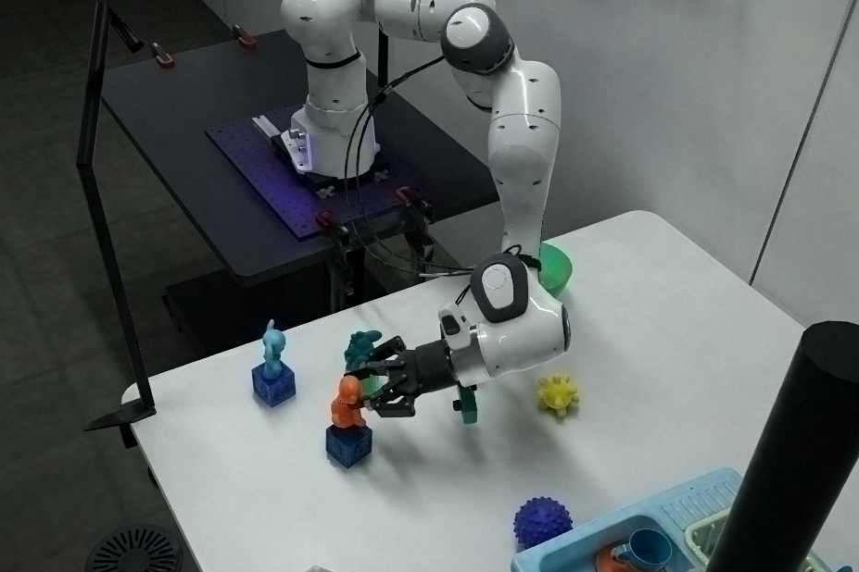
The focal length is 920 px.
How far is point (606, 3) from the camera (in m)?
1.94
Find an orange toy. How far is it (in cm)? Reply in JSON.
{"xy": [340, 418], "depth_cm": 143.6}
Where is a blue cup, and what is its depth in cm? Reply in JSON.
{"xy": [642, 554], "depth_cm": 128.7}
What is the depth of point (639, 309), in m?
1.78
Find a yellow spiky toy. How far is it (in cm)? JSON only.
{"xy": [561, 394], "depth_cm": 154.4}
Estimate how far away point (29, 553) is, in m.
2.12
